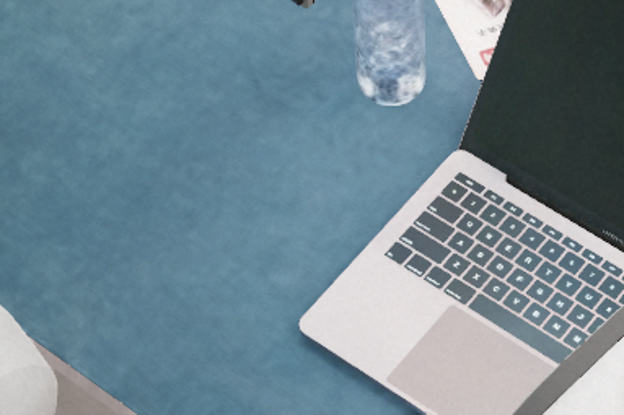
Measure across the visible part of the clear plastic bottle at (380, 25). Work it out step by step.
Physical span ~ 5.7 cm
Endpoints: (353, 26), (425, 24)
Apparent span = sqrt((425 - 353)**2 + (26 - 24)**2) = 72 px
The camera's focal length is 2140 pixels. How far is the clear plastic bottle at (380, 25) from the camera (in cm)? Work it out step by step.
Depth = focal length * physical span / apparent span = 2140 * 5.7 / 72 = 169.4 cm
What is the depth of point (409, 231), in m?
1.695
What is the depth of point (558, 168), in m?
1.705
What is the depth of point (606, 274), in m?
1.675
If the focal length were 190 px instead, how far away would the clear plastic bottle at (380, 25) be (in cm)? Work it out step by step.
Depth = focal length * physical span / apparent span = 190 * 5.7 / 72 = 15.0 cm
